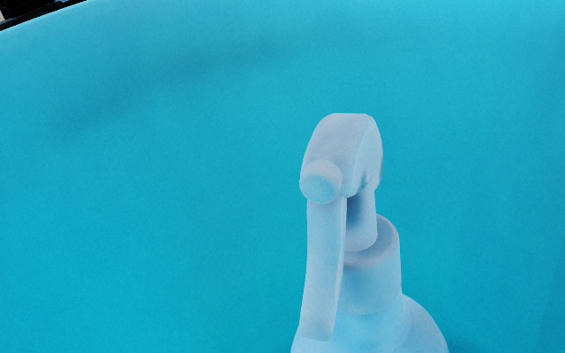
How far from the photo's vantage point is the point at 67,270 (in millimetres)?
224

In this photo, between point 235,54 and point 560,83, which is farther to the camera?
point 235,54

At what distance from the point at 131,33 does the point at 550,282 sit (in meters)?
0.260

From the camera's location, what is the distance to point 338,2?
26.2 cm

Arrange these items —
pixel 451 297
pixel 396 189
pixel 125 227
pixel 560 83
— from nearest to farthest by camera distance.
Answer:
pixel 560 83 < pixel 125 227 < pixel 396 189 < pixel 451 297

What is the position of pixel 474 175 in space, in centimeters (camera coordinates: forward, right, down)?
(28.1, 11.1, -0.1)

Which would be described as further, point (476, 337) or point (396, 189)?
point (476, 337)

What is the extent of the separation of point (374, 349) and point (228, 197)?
5.78 inches

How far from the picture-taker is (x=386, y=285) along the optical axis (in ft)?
0.550

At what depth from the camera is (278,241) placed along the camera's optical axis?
0.328 m

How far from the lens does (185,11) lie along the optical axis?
0.251m

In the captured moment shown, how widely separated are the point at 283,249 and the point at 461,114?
0.143 metres

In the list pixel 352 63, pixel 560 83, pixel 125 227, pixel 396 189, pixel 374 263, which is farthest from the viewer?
pixel 396 189

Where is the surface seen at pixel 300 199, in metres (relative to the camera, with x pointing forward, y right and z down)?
(0.319, 0.012, 0.015)

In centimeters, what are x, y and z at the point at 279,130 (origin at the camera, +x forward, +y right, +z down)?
(29.5, -0.2, -2.8)

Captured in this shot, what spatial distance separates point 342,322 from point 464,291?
0.178m

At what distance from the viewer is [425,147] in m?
0.290

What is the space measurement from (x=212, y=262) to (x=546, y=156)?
19.9 cm

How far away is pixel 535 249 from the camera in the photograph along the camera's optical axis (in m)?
0.272

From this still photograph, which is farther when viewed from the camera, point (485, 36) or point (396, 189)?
point (396, 189)

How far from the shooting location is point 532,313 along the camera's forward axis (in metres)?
0.290

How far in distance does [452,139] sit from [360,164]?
0.157 metres

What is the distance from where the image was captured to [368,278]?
0.533 feet
